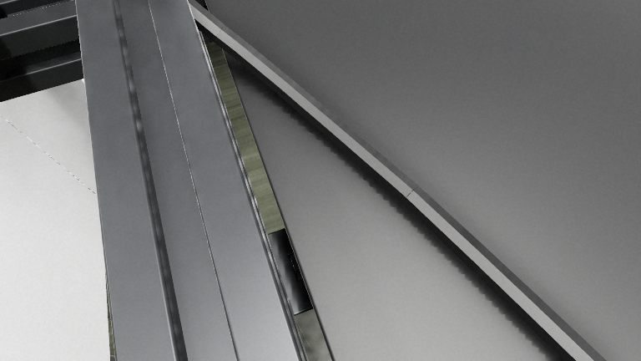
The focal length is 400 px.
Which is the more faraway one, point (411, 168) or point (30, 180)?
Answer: point (30, 180)
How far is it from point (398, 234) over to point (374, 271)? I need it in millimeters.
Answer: 12 millimetres
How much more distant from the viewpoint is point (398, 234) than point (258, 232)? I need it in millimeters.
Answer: 24 millimetres
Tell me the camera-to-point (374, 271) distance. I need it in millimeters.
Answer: 98 millimetres
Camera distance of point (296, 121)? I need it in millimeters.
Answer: 120 millimetres
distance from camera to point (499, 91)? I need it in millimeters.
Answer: 123 millimetres
